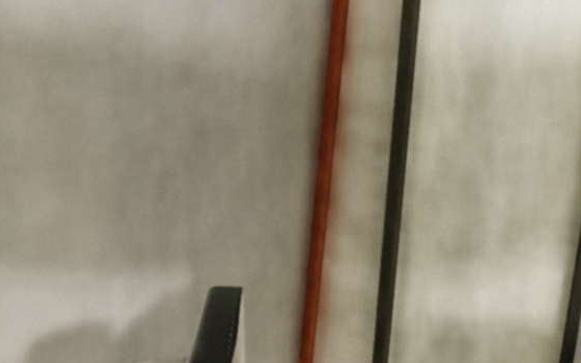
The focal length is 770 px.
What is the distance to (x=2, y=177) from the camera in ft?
0.434

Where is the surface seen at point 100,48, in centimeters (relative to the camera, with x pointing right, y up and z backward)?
(-3.7, 2.6, -14.7)

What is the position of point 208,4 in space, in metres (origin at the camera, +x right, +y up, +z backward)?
(-0.019, 0.040, -0.175)

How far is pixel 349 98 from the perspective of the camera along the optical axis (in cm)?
23.5

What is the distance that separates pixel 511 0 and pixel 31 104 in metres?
0.096

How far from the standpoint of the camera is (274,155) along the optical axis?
215 millimetres

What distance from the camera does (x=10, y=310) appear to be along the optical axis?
14.0cm

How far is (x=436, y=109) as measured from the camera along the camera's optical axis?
171 mm

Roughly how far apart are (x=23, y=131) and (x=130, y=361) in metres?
0.065

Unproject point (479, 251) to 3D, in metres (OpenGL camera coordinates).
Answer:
(0.042, -0.016, -0.174)

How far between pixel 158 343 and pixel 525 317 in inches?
3.35

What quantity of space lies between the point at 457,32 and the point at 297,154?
7.5cm

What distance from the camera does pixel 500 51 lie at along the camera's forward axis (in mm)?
161

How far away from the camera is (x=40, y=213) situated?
0.142 m

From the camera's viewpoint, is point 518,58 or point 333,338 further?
point 333,338

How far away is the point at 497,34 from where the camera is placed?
16.0 cm

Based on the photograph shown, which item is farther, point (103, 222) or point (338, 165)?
point (338, 165)

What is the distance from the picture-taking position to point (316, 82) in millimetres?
229

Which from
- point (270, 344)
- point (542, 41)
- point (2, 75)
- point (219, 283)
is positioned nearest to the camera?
point (2, 75)

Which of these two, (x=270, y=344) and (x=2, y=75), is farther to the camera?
(x=270, y=344)

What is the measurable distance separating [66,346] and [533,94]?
109mm

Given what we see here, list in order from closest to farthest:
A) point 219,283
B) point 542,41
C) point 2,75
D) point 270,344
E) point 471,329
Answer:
point 2,75
point 542,41
point 471,329
point 219,283
point 270,344

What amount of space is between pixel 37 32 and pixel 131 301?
0.215 feet
